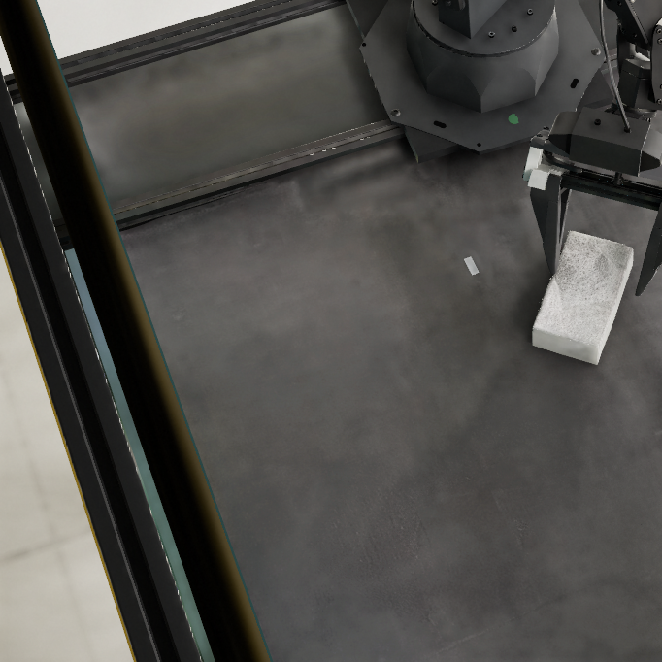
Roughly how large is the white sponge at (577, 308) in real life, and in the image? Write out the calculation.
True span ≈ 10.7 cm
Edge pixels: (562, 355), (601, 238)
Span in pixels = √((601 − 562)² + (355 − 238)²) = 123 px
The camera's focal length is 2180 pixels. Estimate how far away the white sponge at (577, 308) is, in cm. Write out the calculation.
Distance = focal length × true span / span in pixels = 2180 × 10.7 / 123 = 189.6 cm
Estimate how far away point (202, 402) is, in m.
1.793
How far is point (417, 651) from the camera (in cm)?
168.0
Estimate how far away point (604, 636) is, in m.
1.686
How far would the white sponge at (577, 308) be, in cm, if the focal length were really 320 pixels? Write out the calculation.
Distance = focal length × true span / span in pixels = 320 × 10.7 / 123 = 27.8 cm
